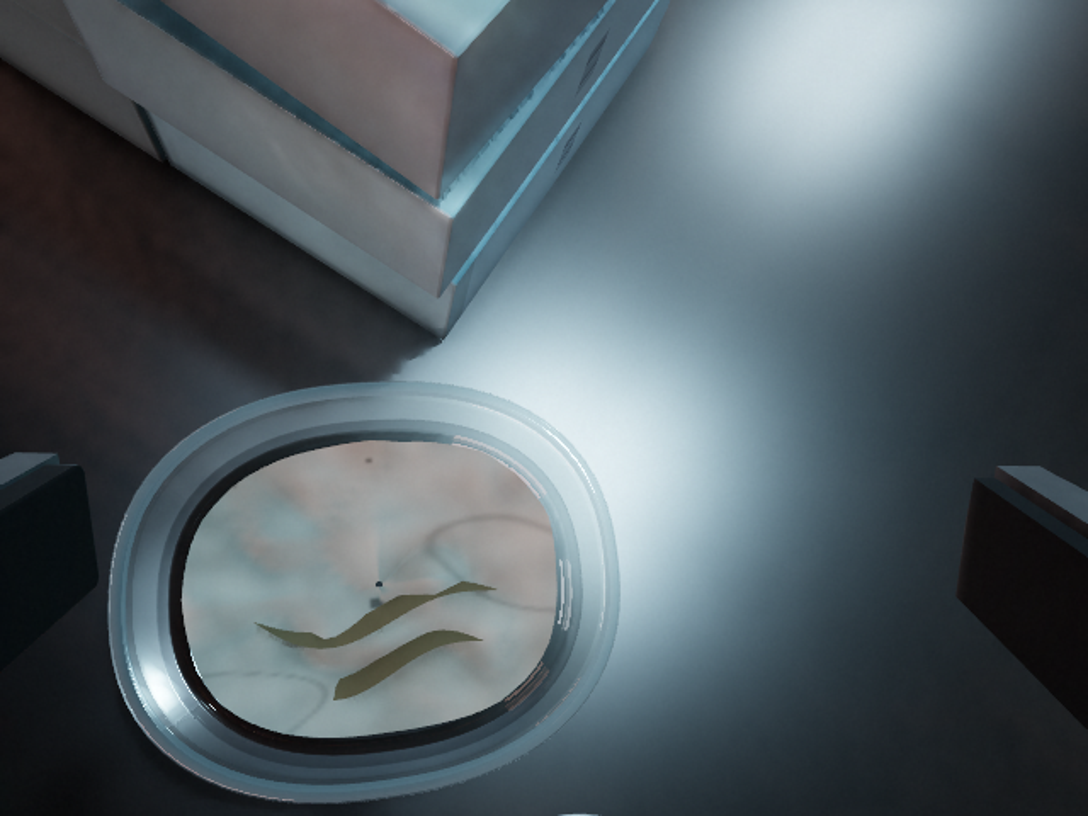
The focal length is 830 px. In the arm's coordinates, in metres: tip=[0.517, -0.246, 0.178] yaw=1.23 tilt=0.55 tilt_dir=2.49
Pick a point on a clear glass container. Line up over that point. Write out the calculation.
Clear glass container: at (405, 514)
Going straight down, the gripper lands at: (420, 597)
Error right in the image: about -0.007 m
Error up in the image: about 0.031 m
Image right, in the arm's axes = (cos(yaw), sin(yaw)) = (cos(1.23), sin(1.23)) = (0.334, 0.942)
Image up, in the arm's axes = (-sin(yaw), cos(yaw)) = (-0.942, 0.334)
Move = error right * image right + error up * image up = -0.007 * (0.334, 0.942) + 0.031 * (-0.942, 0.334) = (-0.032, 0.004) m
Target = tip + move = (0.517, -0.246) + (-0.032, 0.004) = (0.485, -0.242) m
Length of the move = sqrt((-0.032)^2 + 0.004^2) = 0.032 m
Already lined up (within 0.02 m)? 0.032 >= 0.02, so no
